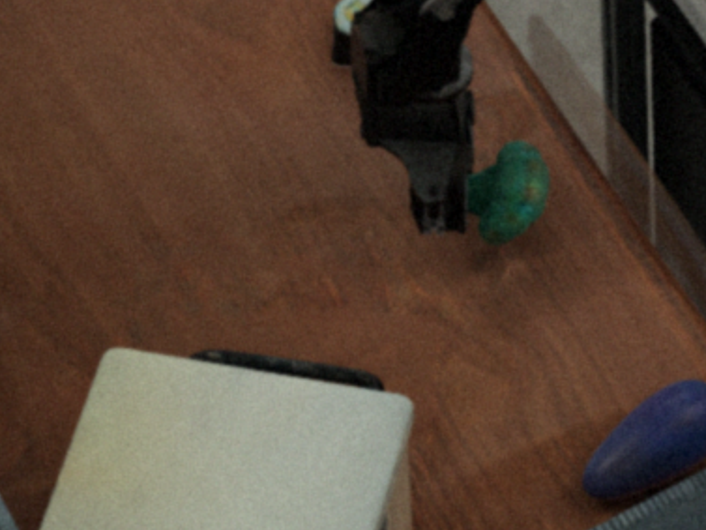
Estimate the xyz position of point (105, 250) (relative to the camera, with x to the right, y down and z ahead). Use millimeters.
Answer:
(-123, -7, 2502)

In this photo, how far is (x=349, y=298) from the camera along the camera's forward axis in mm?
2473

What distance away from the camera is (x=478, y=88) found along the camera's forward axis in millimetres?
2553

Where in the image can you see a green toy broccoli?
(517,178)

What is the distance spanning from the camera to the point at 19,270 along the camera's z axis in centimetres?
249.7

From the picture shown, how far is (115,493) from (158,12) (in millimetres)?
395

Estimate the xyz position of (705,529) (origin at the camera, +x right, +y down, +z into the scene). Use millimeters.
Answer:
(158, 119, 2259)

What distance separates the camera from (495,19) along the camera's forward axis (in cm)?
258.4

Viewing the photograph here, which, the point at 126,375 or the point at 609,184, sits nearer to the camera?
the point at 126,375

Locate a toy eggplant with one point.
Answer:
[633,463]

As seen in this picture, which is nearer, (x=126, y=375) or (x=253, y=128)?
(x=126, y=375)

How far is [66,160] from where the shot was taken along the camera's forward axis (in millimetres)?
2540

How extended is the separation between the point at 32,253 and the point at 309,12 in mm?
205

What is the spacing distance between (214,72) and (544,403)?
27.4 cm

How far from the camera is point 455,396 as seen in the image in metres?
2.431

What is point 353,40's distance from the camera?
2.365 meters

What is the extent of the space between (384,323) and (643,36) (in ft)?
1.405

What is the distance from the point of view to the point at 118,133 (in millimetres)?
2549
